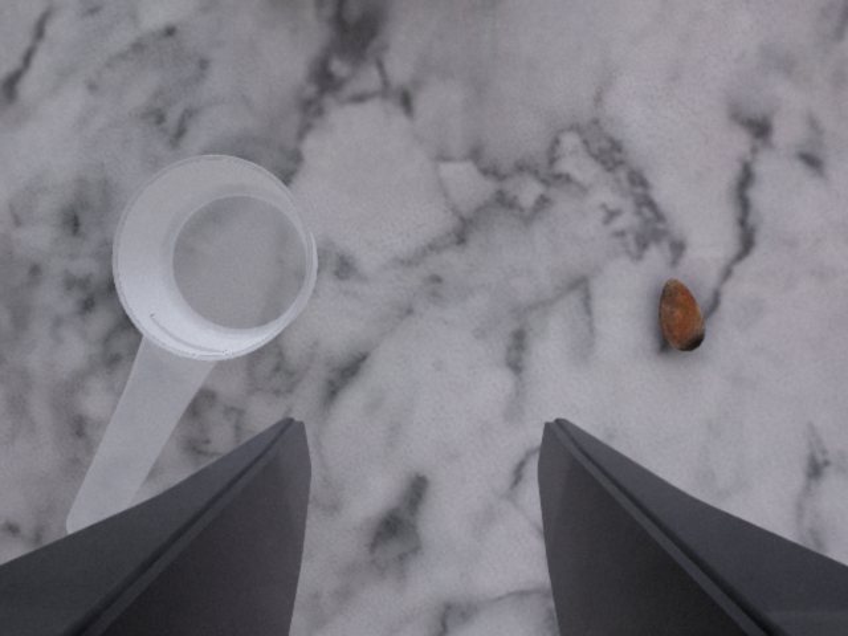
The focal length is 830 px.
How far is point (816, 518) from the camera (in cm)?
25.9
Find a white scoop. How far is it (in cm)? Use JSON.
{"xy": [224, 264], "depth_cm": 23.8}
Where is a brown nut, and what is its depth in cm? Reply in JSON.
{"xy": [688, 314], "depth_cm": 24.4}
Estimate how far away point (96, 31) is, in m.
0.233
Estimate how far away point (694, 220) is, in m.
0.252
